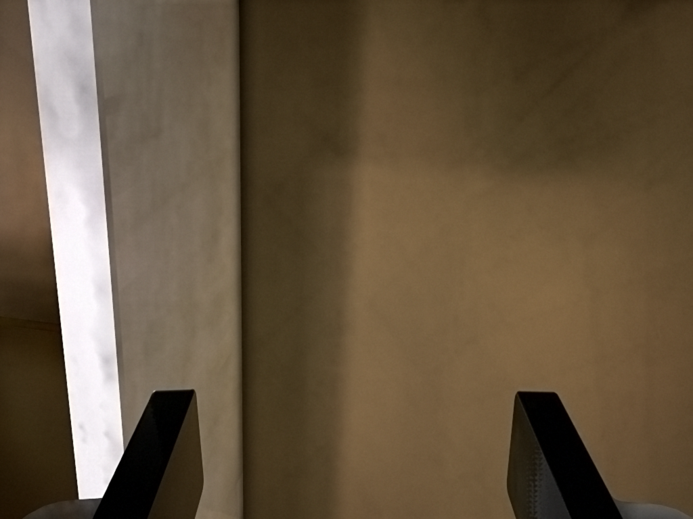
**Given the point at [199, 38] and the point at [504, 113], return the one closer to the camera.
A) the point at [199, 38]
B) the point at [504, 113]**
A

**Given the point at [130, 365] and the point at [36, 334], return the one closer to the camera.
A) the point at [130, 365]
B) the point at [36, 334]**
A

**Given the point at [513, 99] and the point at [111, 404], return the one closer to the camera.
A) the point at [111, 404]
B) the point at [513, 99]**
A

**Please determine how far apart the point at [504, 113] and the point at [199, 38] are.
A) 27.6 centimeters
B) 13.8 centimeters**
B

